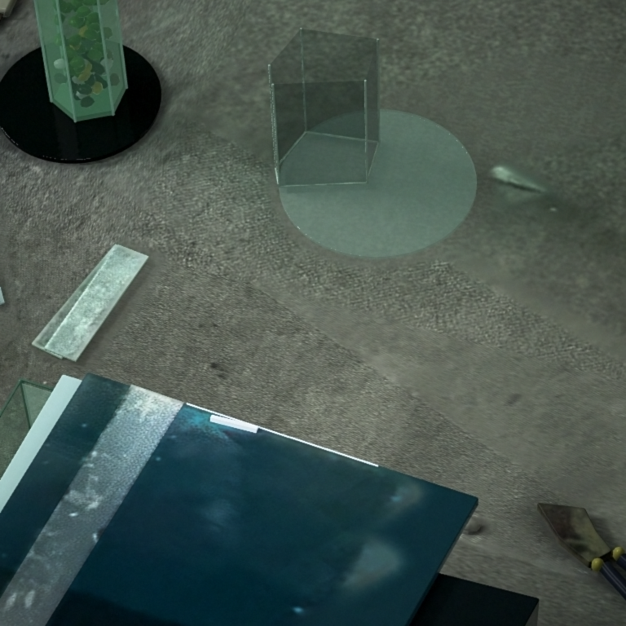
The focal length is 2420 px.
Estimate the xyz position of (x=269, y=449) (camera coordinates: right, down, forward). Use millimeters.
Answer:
(-36, 114, 2012)

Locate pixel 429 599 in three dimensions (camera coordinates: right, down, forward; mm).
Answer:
(93, 229, 1928)

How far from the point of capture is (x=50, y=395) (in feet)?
6.778

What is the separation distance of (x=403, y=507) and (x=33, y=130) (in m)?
0.737

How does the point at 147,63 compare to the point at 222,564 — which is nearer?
the point at 222,564

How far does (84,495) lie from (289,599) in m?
0.199

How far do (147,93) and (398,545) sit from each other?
2.502 feet

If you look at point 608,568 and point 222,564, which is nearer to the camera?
point 222,564

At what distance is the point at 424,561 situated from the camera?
1939 millimetres

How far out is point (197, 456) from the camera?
201.0 cm

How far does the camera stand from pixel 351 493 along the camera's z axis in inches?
78.02

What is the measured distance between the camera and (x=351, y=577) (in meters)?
1.931

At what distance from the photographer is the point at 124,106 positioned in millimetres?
2527

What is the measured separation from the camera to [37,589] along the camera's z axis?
1.933m

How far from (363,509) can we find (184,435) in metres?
0.168

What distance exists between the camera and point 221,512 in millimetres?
1974

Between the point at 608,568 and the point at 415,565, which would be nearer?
the point at 415,565
